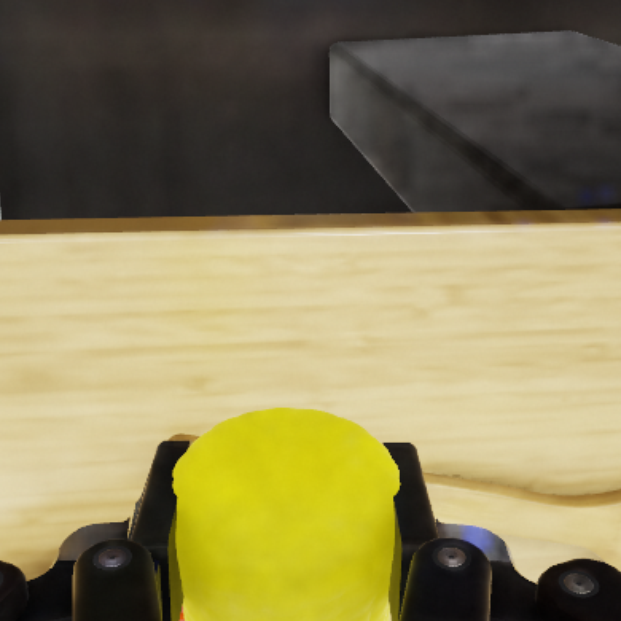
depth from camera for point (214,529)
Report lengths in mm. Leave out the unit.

150

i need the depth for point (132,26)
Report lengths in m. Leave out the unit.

1.044

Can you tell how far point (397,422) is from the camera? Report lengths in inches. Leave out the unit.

13.6

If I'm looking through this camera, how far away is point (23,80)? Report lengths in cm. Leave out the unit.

104.9

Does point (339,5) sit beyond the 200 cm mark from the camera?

No.

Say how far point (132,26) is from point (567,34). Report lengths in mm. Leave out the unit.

543

